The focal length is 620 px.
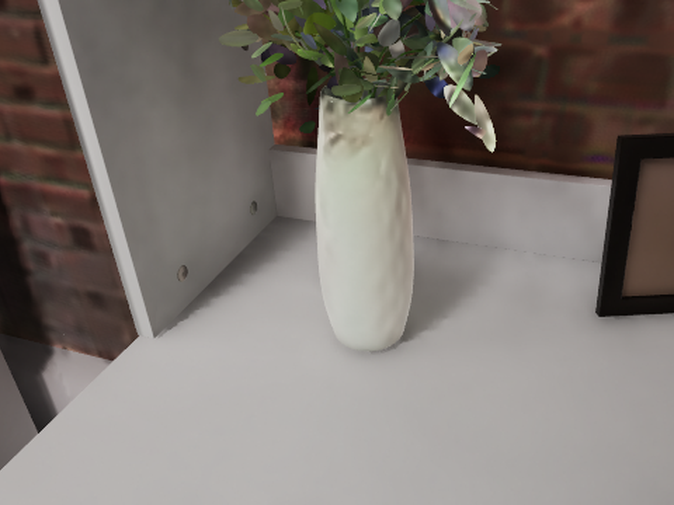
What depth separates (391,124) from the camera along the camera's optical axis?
1.336ft

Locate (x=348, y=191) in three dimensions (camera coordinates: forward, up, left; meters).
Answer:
(0.418, 0.041, -0.008)

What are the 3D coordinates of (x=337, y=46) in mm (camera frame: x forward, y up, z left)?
(342, 113, -1)

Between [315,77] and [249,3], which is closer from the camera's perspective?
[249,3]

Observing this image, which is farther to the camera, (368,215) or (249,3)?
(368,215)

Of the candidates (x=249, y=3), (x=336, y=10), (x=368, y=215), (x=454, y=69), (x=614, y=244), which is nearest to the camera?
(x=454, y=69)

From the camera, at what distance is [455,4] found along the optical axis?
31.8cm

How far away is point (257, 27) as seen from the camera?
0.40 metres

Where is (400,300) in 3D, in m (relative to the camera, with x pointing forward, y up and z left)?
(0.472, -0.037, -0.049)

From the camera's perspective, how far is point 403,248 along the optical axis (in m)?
0.45

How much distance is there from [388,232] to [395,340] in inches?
4.21

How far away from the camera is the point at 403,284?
466 mm

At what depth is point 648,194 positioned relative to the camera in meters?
0.47

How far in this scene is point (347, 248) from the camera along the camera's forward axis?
44.0cm

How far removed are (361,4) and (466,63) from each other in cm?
11.5

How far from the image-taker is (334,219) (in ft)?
1.42

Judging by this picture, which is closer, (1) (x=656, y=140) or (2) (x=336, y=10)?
(2) (x=336, y=10)

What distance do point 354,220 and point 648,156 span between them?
0.23 meters

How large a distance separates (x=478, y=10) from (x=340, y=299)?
0.23m

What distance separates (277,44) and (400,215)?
0.509 ft

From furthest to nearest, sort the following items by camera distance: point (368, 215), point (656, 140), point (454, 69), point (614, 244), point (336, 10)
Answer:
1. point (614, 244)
2. point (656, 140)
3. point (368, 215)
4. point (336, 10)
5. point (454, 69)

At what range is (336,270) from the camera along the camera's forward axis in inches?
17.89

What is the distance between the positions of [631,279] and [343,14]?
0.32 metres
